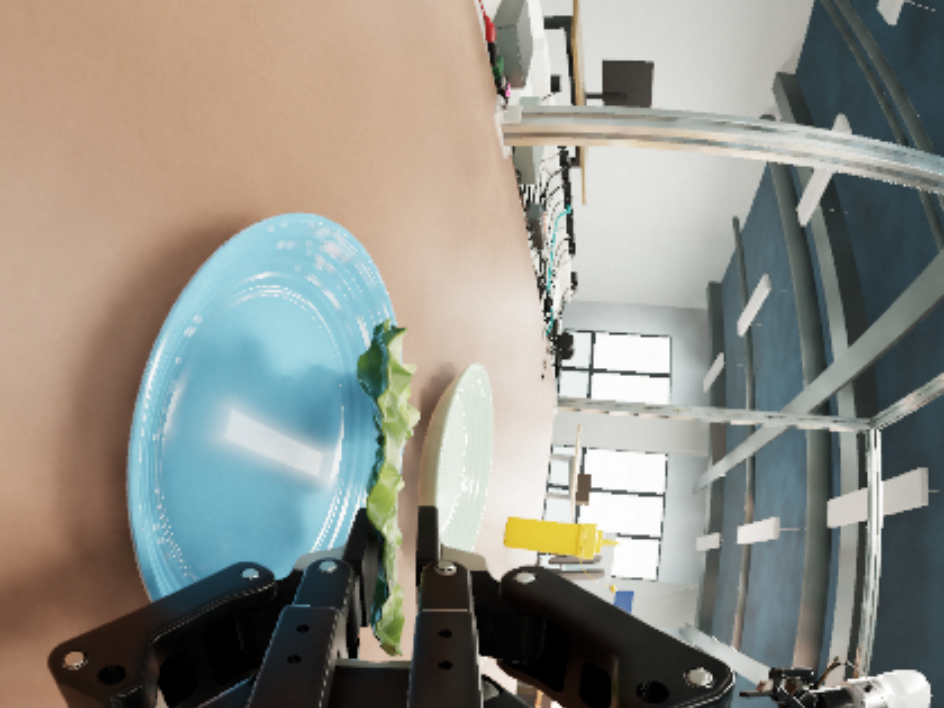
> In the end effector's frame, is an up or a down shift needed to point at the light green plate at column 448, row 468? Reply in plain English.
It's down.
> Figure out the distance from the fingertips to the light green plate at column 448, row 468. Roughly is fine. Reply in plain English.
33 cm, roughly.
